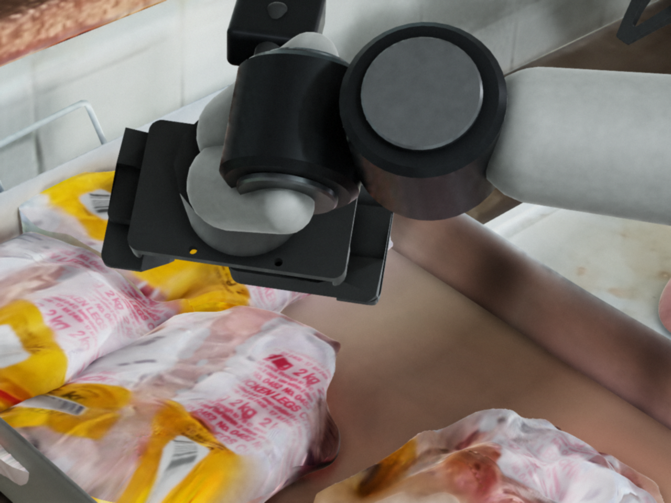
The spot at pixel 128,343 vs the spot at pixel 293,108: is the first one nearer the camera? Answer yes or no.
No.
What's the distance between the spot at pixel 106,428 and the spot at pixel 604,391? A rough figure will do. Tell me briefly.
About 0.4 m, straight-line.
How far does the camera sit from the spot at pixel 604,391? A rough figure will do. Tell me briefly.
Its depth is about 1.3 m.
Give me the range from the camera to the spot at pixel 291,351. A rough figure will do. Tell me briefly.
It's roughly 1.3 m from the lens.
